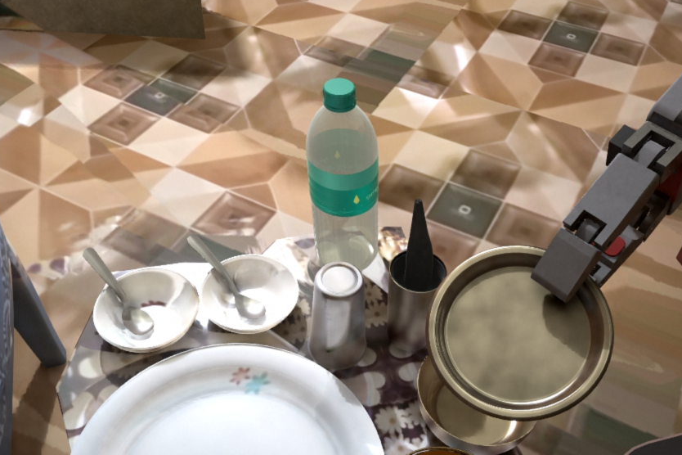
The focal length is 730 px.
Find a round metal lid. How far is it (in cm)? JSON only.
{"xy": [535, 371], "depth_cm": 58.9}
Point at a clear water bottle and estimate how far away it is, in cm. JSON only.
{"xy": [342, 208], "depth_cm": 79.6}
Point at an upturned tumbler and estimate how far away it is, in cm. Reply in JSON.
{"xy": [344, 342], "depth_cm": 75.8}
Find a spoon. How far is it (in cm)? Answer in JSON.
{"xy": [136, 317], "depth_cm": 82.2}
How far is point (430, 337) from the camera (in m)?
0.618
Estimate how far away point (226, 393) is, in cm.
76.0
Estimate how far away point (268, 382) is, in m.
0.758
